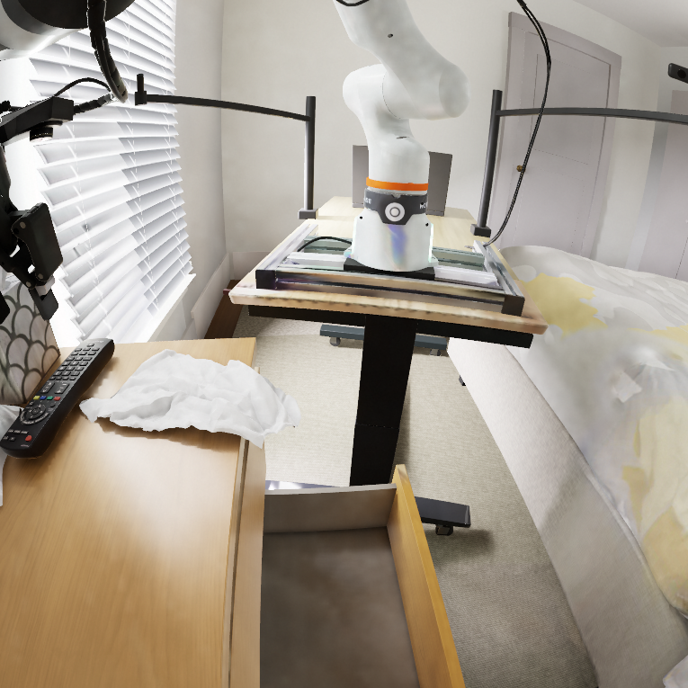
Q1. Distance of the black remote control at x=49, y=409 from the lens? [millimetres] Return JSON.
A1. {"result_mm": 315}

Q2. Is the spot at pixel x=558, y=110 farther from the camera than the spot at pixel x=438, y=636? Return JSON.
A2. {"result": true}

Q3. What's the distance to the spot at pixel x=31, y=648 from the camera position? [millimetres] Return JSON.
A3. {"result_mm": 140}

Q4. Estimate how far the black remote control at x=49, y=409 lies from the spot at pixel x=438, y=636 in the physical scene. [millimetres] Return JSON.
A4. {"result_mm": 553}

